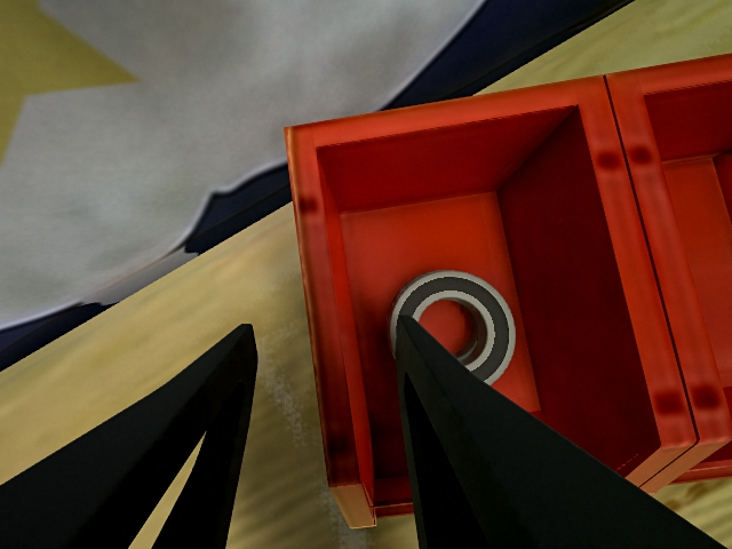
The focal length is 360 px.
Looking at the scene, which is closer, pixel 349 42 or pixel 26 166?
pixel 26 166

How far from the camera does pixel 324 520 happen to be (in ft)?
0.589

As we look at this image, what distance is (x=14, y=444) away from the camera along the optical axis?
0.601ft

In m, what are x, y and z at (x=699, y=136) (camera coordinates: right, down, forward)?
(0.146, -0.061, 0.171)

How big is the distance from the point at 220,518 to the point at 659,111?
0.621ft

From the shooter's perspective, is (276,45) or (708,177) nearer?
(276,45)

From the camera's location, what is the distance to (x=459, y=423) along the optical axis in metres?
0.052

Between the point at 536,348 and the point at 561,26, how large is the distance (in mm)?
178

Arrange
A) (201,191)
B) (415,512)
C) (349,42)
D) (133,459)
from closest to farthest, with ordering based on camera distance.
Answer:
1. (133,459)
2. (415,512)
3. (349,42)
4. (201,191)

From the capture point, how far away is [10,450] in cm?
18.3

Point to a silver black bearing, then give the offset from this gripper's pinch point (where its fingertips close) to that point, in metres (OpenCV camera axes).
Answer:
[501, 326], offset (0.070, 0.006, 0.064)

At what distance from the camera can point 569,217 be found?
141 millimetres

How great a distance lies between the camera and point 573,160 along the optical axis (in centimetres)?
13.4

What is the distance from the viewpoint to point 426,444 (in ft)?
0.266

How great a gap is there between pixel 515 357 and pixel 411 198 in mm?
95

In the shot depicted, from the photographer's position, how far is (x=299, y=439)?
0.184m

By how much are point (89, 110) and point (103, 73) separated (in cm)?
1.4

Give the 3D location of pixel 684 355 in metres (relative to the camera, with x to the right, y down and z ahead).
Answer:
(0.096, 0.024, 0.117)
